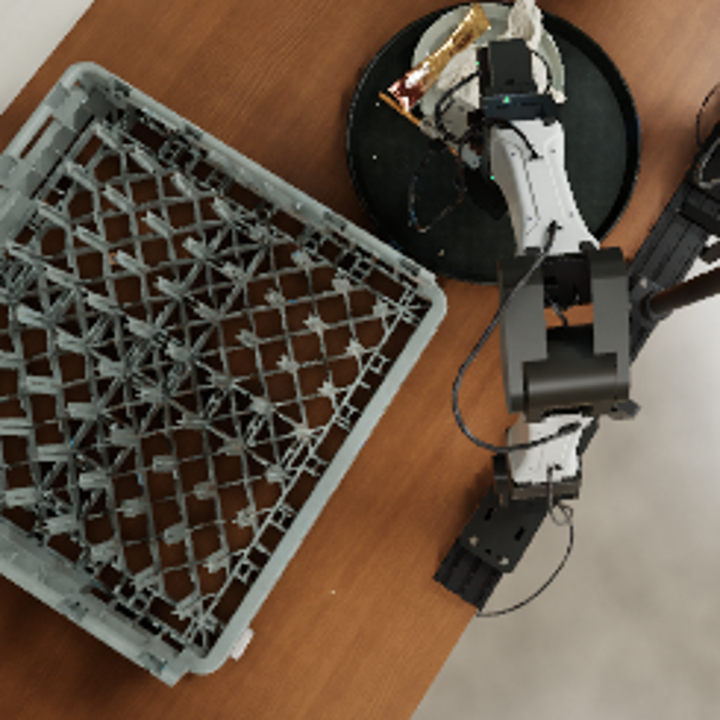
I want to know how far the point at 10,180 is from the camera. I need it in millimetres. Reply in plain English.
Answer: Its depth is about 1066 millimeters.
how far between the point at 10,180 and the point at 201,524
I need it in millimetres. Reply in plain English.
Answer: Estimated: 436 millimeters.
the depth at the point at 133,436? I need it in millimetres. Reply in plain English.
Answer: It's roughly 1061 millimeters from the lens.
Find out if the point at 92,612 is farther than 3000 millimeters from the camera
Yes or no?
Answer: No.
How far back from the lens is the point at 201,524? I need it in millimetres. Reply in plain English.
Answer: I'd say 1089 millimeters.
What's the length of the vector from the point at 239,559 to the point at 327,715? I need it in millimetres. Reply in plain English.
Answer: Estimated: 193 millimeters.
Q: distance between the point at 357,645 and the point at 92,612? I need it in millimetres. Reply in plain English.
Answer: Just about 279 millimeters.
